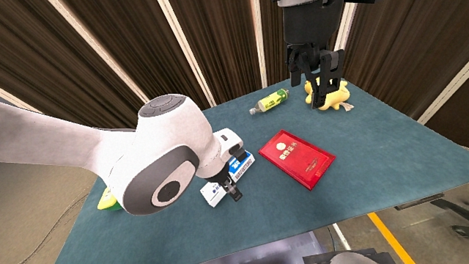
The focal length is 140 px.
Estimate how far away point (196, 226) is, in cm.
45.8
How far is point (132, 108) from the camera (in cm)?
124.0
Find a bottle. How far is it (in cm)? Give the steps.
Pixel: (285, 94)
Endpoints: (253, 110), (288, 91)
Size in the image = sqrt((288 - 253)^2 + (110 - 91)^2) = 40 px
True size: about 20.1 cm
Depth = focal length * true size / size in the image = 140 * 20.1 / 40 = 70.3 cm
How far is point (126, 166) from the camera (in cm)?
17.7
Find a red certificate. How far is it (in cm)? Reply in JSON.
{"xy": [297, 152], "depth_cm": 52.0}
